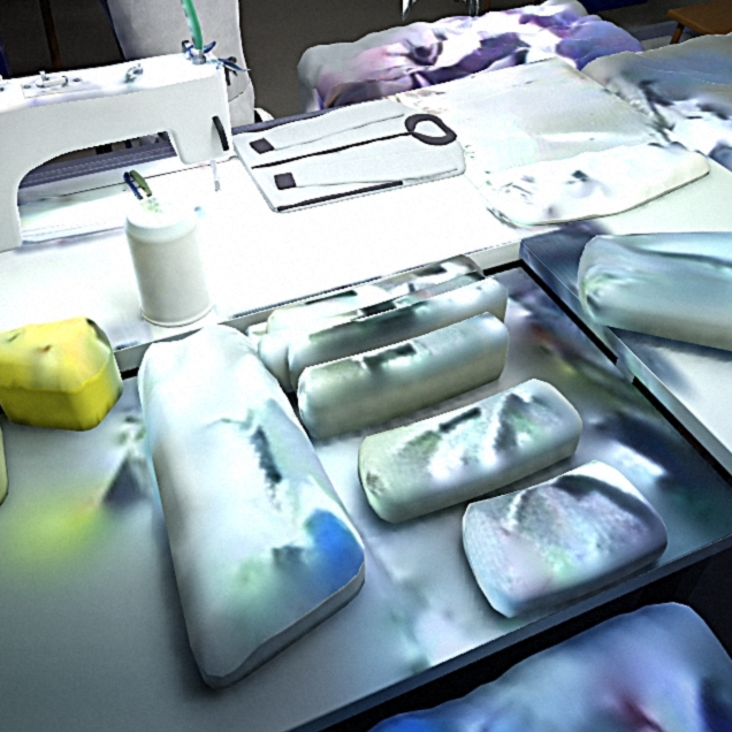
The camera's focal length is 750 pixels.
> Which is at a greater distance from the camera, the grey garment at pixel column 337, row 139 or the yellow block at pixel column 75, row 390?
the grey garment
> which of the surface at column 704, row 246 and the surface at column 239, row 601 does the camera see from farther away
the surface at column 704, row 246
> Please compute the straight-line distance between the grey garment at pixel column 337, row 139 and the surface at column 704, row 246.
66.4 centimetres
> How far is the surface at column 52, row 425 located from the yellow block at pixel column 75, row 390?
8.1 centimetres
> what's the real distance the surface at column 106, row 370 to the surface at column 647, row 313
68.8 centimetres
> i need the depth for the surface at column 149, row 363
92.6 centimetres
